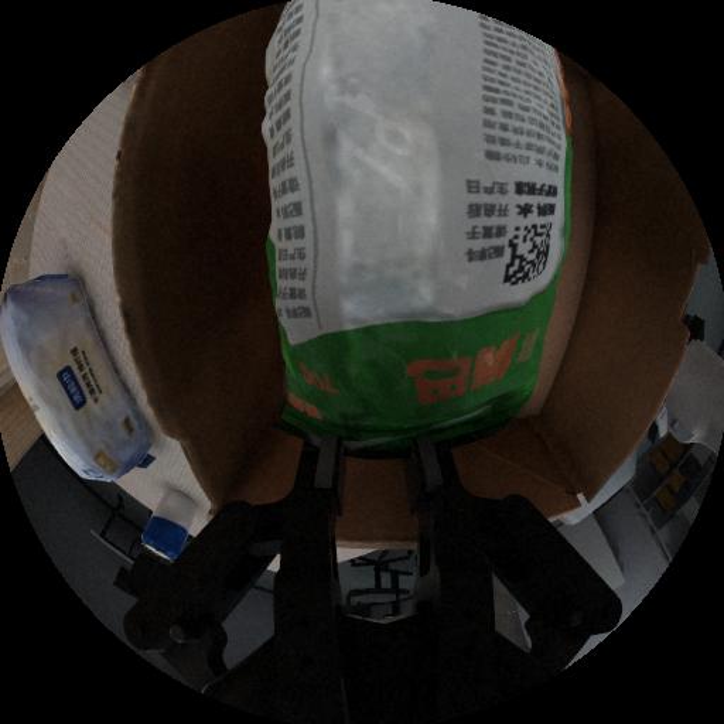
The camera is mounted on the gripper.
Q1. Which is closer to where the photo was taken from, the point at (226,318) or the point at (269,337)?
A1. That's the point at (226,318).

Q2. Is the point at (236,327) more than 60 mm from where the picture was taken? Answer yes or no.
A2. yes

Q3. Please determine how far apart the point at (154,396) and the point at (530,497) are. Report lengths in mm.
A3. ~212 mm

